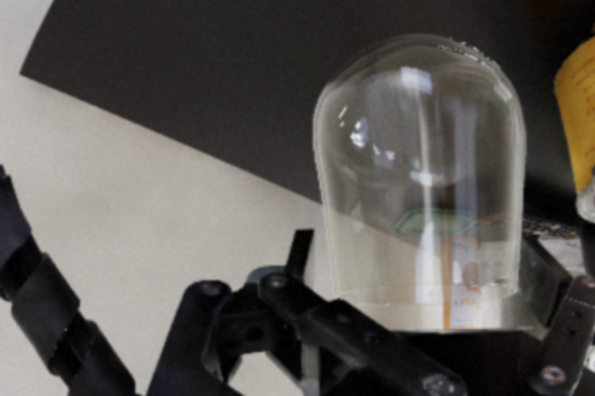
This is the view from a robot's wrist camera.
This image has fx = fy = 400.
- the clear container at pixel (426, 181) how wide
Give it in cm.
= 7.5
